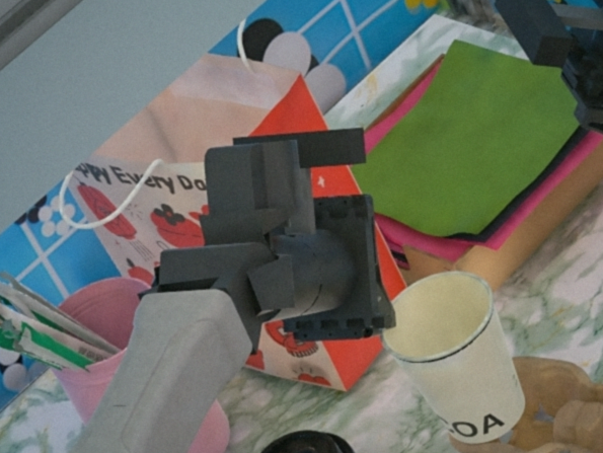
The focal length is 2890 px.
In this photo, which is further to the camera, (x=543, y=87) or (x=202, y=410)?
(x=543, y=87)

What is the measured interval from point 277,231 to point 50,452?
52.7cm

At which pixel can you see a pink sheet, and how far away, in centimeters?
(513, 224), 238.6 centimeters

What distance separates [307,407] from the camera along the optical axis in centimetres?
240.9

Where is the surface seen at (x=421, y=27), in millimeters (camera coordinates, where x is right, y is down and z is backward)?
(114, -189, -2750)

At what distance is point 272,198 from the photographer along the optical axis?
75.93 inches

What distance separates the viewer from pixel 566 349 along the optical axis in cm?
234.4

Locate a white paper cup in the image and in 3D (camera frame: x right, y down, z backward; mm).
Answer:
(460, 317), at (118, 68, -2140)

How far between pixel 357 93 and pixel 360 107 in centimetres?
2.3

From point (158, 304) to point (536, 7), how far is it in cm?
45.5

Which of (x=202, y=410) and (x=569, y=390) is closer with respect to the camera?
(x=202, y=410)

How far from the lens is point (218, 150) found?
1.925m

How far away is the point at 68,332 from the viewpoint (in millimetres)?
2388

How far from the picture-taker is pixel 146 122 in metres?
2.469

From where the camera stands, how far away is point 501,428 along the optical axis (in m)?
2.125

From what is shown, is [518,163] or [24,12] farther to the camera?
[518,163]

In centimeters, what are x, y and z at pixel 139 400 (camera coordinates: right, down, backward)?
(-9.9, 10.7, -177.3)

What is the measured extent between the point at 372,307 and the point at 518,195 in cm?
42.3

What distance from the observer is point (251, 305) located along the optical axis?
187.0 centimetres
